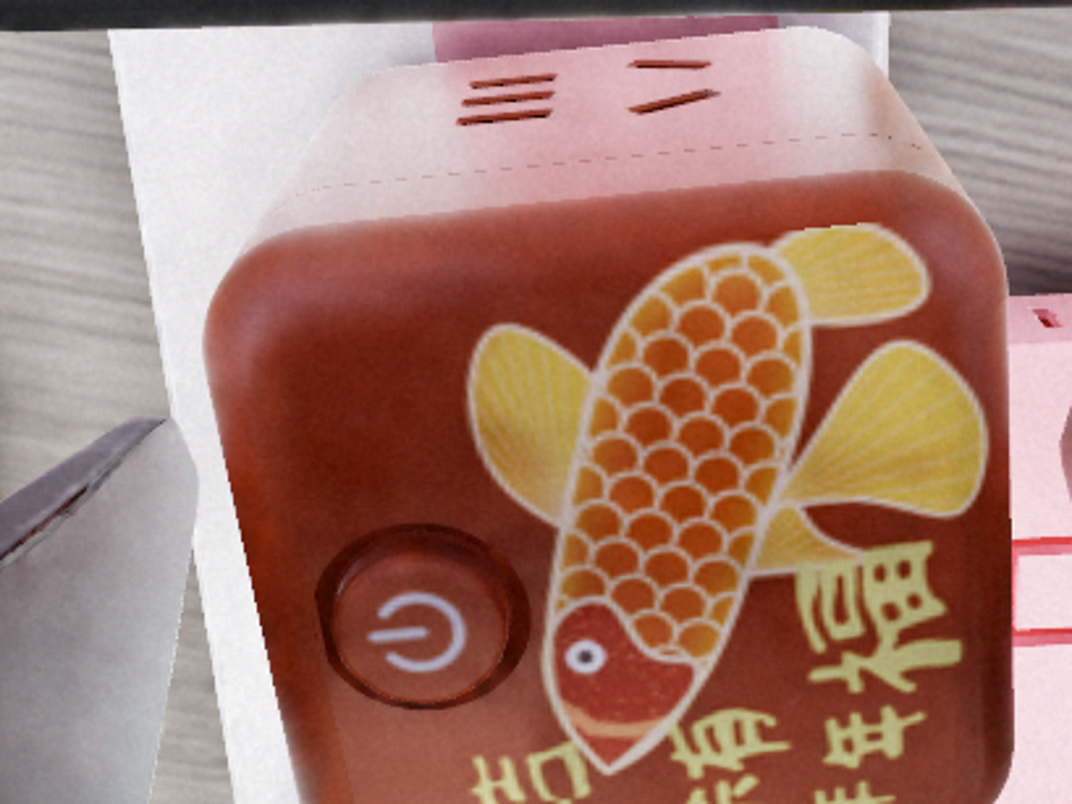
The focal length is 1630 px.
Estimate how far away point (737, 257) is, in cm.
10.9
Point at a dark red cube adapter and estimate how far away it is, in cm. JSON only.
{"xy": [766, 320], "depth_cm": 11.0}
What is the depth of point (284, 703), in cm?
12.3
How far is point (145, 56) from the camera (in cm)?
16.1
